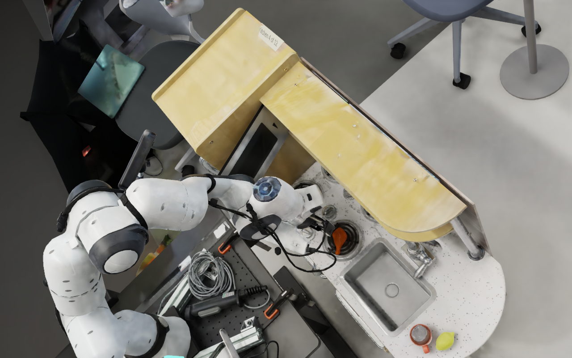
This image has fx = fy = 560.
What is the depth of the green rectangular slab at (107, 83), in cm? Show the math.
Physical span ≈ 27.1 cm
Edge pixels: (94, 105), (126, 55)
Span in pixels = √((126 − 94)² + (105 − 55)²) = 59 px
Depth = focal length × physical span / span in pixels = 560 × 27.1 / 59 = 257.2 cm
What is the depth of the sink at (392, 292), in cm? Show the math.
Physical span ≈ 25.1 cm
Edge pixels: (357, 256), (416, 318)
Span in pixels = √((416 − 357)² + (318 − 256)²) = 86 px
Depth = focal length × physical span / span in pixels = 560 × 25.1 / 86 = 163.4 cm
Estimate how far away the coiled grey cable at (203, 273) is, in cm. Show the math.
Physical span ≈ 12.5 cm
Edge pixels: (187, 279), (227, 267)
Span in pixels = √((227 − 187)² + (279 − 267)²) = 42 px
Depth = focal length × physical span / span in pixels = 560 × 12.5 / 42 = 166.7 cm
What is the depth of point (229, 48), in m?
1.626
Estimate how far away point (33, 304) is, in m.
2.931
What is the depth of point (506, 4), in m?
2.450
